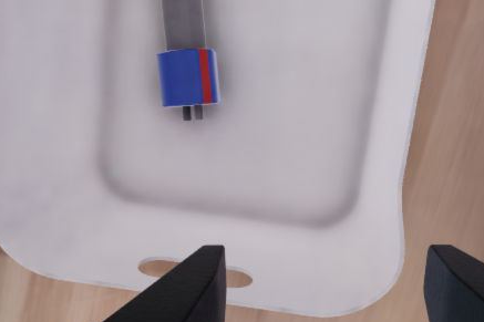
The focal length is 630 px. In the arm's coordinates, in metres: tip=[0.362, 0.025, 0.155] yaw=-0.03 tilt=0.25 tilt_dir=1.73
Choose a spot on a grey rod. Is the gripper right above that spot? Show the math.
Grey rod: pixel (179, 8)
Going straight down, the gripper lands at: (314, 162)
Offset right in the image: about -0.052 m
Offset up in the image: about 0.060 m
Image right, in the arm's axes = (cos(yaw), sin(yaw)) = (cos(-0.03), sin(-0.03)) = (1.000, -0.030)
Image up, in the arm's axes = (-sin(yaw), cos(yaw)) = (0.030, 1.000)
Move = offset right * image right + offset up * image up = -0.052 * (1.000, -0.030) + 0.060 * (0.030, 1.000) = (-0.050, 0.062) m
Goal = tip + move = (0.362, 0.025) + (-0.050, 0.062) = (0.312, 0.087) m
Length of the move = sqrt((-0.050)^2 + 0.062^2) = 0.080 m
Lined up (within 0.02 m)? 0.080 >= 0.02, so no
